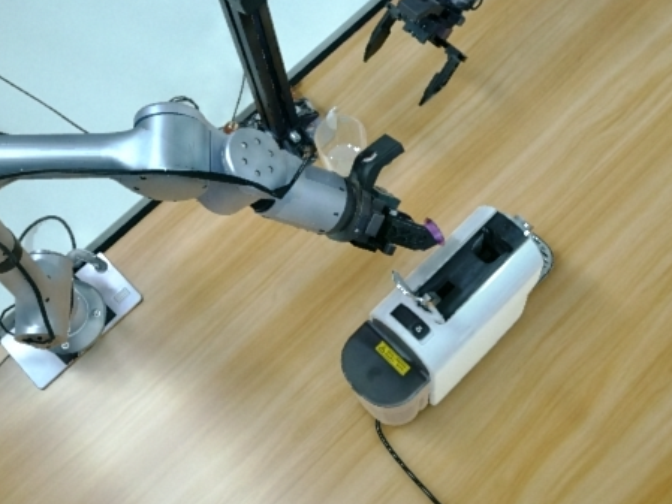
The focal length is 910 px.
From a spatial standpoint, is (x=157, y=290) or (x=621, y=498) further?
(x=157, y=290)

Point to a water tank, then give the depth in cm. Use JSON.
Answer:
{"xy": [376, 385], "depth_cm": 104.9}

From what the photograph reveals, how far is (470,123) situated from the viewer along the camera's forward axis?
4.392 feet

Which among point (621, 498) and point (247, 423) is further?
point (247, 423)

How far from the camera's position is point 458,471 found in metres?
1.170

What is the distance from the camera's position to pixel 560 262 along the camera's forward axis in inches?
49.33

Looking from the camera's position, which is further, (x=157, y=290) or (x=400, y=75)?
(x=400, y=75)

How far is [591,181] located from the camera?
1289 mm

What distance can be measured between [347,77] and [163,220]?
35.2 cm

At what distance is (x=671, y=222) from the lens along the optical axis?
1.258 metres

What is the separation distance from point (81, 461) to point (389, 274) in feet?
1.583

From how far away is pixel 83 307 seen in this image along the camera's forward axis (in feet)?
4.063

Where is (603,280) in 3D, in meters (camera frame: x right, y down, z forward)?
(0.363, 0.038, 1.238)

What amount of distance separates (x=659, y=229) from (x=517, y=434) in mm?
349

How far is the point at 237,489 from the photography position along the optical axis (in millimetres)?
1188

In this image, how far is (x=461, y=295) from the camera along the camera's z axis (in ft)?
3.368

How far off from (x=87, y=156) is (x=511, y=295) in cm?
51.3

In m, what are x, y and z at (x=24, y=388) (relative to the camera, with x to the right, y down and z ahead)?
(-0.427, 0.187, 1.262)

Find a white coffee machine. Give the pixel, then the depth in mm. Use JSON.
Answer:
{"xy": [448, 320], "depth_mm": 1018}
